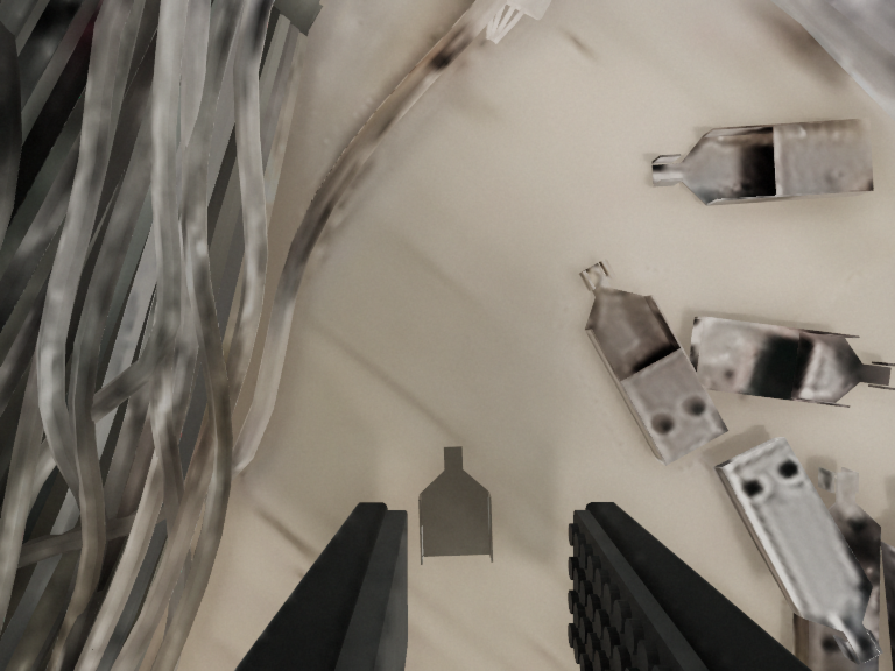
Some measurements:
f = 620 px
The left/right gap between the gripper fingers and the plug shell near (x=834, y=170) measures 5.8 cm to the right.
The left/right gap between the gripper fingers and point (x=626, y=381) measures 2.4 cm to the right.
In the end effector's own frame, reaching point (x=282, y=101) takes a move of 3.4 cm to the left, 7.4 cm up and 1.7 cm forward.
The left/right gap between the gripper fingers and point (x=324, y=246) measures 2.7 cm to the left.
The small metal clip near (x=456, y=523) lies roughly 1.9 cm from the fingertips.
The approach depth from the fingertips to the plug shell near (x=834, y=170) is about 1.5 cm.
